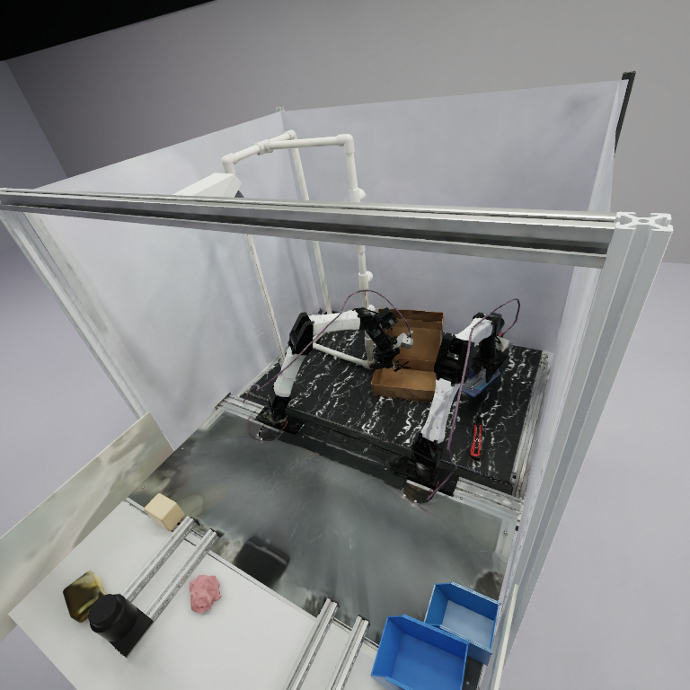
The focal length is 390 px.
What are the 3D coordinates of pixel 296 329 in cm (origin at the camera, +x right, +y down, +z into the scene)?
(-17.3, -5.7, 139.7)

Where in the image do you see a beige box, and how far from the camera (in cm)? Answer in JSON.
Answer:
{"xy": [166, 508], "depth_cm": 122.8}

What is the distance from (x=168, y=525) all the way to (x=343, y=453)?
0.61 meters

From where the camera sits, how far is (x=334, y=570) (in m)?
1.08

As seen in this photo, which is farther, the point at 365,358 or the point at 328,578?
the point at 365,358

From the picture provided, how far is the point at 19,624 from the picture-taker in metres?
1.08

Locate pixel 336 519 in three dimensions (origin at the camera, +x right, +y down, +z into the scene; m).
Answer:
(-0.026, 0.541, 1.202)

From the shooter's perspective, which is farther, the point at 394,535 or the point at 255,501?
the point at 255,501

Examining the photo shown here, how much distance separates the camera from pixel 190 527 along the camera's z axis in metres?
1.23

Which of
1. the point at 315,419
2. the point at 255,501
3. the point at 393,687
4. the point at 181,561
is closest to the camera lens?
the point at 393,687

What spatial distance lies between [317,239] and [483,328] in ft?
2.84

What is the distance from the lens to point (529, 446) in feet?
4.48

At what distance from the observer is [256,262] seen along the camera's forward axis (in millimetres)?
1476

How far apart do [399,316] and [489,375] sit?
0.42 m

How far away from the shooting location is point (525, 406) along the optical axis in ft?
4.78

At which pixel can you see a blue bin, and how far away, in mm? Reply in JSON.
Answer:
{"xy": [417, 651], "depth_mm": 913}

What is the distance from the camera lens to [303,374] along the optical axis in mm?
1777

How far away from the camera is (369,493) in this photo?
125.6cm

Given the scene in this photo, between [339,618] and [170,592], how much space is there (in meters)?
0.47
